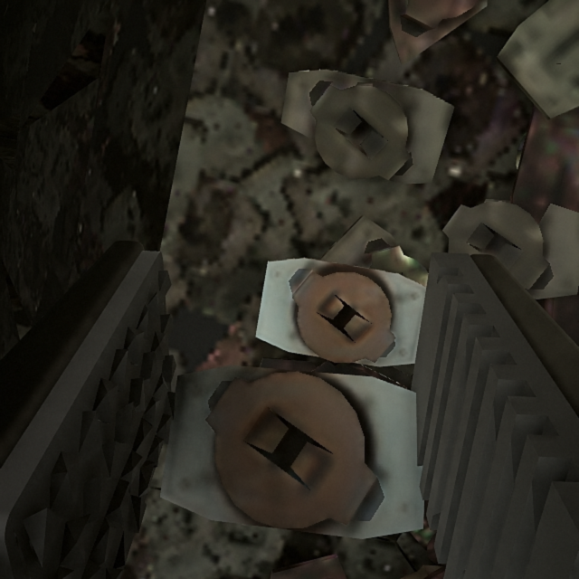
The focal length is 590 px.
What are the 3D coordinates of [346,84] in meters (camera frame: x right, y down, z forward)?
(0.010, -0.037, 0.106)

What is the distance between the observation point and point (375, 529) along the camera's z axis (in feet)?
0.21

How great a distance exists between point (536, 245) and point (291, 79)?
54 mm

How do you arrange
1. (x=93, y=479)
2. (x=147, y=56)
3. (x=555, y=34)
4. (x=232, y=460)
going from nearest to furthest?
(x=93, y=479), (x=232, y=460), (x=555, y=34), (x=147, y=56)

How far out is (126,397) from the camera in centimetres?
5.2

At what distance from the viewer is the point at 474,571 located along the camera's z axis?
0.05m

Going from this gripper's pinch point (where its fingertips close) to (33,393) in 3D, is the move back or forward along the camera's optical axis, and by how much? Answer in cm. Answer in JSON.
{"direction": "back", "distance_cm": 3.0}

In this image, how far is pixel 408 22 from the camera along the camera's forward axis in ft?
0.35

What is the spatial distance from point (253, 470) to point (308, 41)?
0.08 metres

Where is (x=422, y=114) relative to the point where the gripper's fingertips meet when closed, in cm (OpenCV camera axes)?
(2.3, -3.8, 3.7)

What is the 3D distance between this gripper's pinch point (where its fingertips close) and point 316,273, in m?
0.04

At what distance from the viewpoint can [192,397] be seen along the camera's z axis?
0.07 metres

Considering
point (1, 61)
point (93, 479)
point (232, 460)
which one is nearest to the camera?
point (93, 479)

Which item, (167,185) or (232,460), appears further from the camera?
(167,185)

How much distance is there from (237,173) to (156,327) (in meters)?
0.06

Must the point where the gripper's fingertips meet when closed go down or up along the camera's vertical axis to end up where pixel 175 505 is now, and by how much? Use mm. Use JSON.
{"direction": "down", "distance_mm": 41}

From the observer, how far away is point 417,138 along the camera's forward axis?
10.9 cm

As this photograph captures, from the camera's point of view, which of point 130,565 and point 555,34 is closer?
point 555,34

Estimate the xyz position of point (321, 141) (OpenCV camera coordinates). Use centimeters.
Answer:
(0.6, -2.7, 10.8)

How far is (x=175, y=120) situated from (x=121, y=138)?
0.081 ft

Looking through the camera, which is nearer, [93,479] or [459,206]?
[93,479]

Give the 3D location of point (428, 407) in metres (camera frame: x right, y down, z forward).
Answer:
(0.015, 0.013, 0.063)

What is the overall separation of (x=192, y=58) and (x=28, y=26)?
4.54 inches

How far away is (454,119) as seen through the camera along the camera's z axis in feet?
0.36

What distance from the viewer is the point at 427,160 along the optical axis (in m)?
0.11

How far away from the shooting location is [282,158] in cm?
11.3

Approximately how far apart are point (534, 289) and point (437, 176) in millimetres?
28
